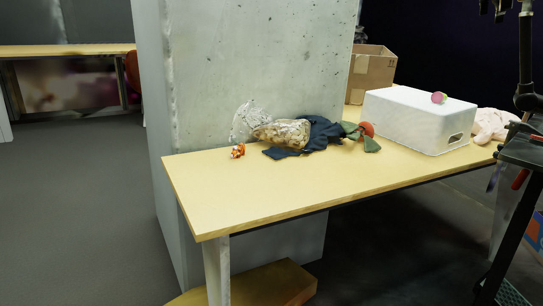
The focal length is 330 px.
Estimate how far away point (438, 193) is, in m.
2.477
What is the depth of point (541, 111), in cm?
113.5
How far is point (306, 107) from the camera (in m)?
1.345
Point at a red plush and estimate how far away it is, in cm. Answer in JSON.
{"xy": [363, 129], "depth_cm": 130.9}
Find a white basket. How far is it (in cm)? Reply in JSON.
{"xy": [416, 113], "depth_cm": 125.4}
